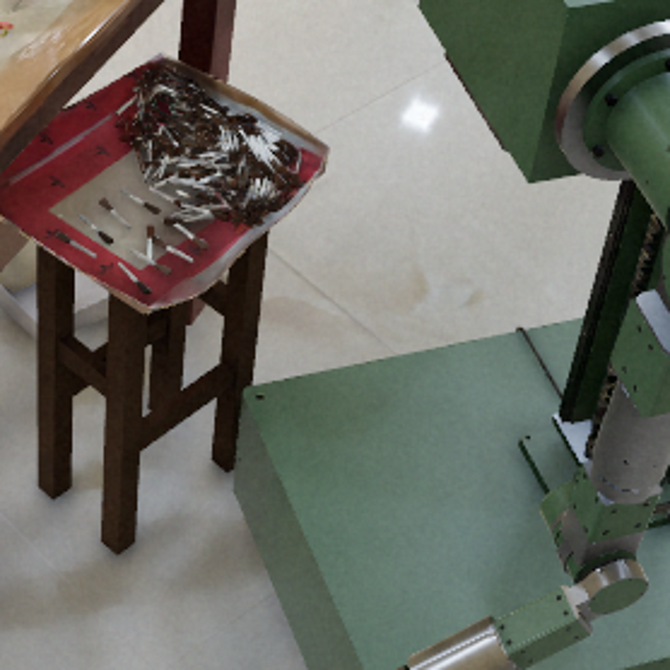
If I'm looking through this camera, how far away is the wooden stool seen at (167,406)? Reply in plain English.
=> The image puts the wooden stool seen at (167,406) at a depth of 2.55 meters.
how far apart the red tray seen at (54,198) and pixel (560,656)
Reply in plain English.
=> Measured point to point, the red tray seen at (54,198) and pixel (560,656) are 0.78 meters apart.
From the camera, how far is pixel (6,319)? Reply in plain English.
=> From where the picture was taken, pixel (6,319) is about 2.91 meters away.
What's the depth of the red tray seen at (54,198) in this frame? Reply in plain English.
=> From the look of it, the red tray seen at (54,198) is 2.34 meters from the camera.
distance from camera to pixel (169,333)? Reply in plain English.
=> The camera's distance to pixel (169,333) comes out to 2.68 meters.
Please compare pixel (155,543) and pixel (560,656) and say which is nearer to the camera. Reply in plain English.
=> Between pixel (155,543) and pixel (560,656), the lens is nearest to pixel (560,656).
From this vantage point, how far off is pixel (61,639)? Reply in plain English.
=> From the lens, pixel (61,639) is about 2.55 meters away.
